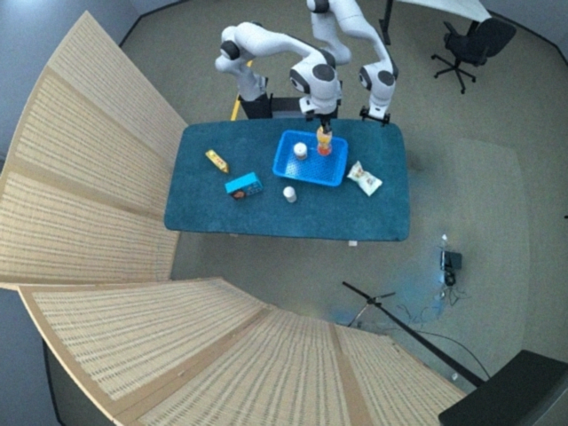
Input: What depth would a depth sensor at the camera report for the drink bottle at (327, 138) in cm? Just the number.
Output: 100.9
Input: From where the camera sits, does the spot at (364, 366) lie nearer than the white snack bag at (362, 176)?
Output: Yes.
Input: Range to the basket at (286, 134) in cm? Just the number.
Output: 126.5
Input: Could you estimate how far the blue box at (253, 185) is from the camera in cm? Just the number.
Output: 121.6
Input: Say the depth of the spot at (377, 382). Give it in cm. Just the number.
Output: 75.0
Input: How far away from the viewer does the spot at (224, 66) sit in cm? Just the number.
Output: 113.1
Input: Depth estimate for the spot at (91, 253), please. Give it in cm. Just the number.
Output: 113.8
